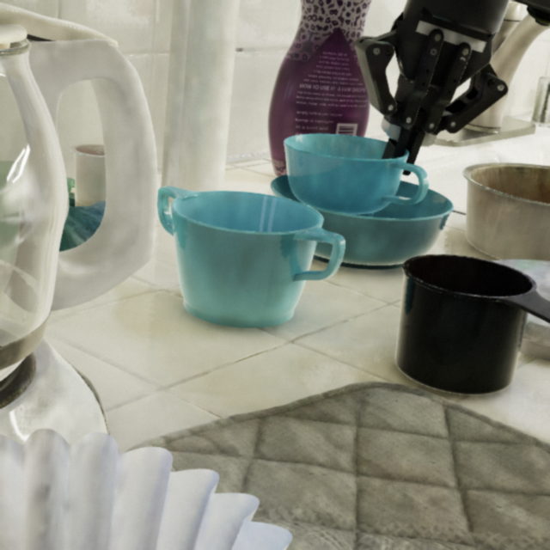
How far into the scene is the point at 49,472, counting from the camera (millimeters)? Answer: The point at 49,472 sits 349 mm from the camera.
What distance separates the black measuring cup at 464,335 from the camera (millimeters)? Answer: Along the camera's viewing axis, the black measuring cup at 464,335 is 570 mm out.
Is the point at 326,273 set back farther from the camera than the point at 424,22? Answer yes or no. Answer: No
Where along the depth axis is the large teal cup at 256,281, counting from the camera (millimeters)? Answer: The camera depth at the large teal cup at 256,281 is 630 mm.
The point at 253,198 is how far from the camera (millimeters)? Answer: The camera sees the point at 253,198 at a depth of 705 mm.
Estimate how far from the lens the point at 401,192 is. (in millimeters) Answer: The depth of the point at 401,192 is 877 mm.
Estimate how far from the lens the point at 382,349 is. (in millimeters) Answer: The depth of the point at 382,349 is 639 mm.
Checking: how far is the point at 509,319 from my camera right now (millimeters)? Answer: Relative to the camera, the point at 509,319 sits at a depth of 571 mm.
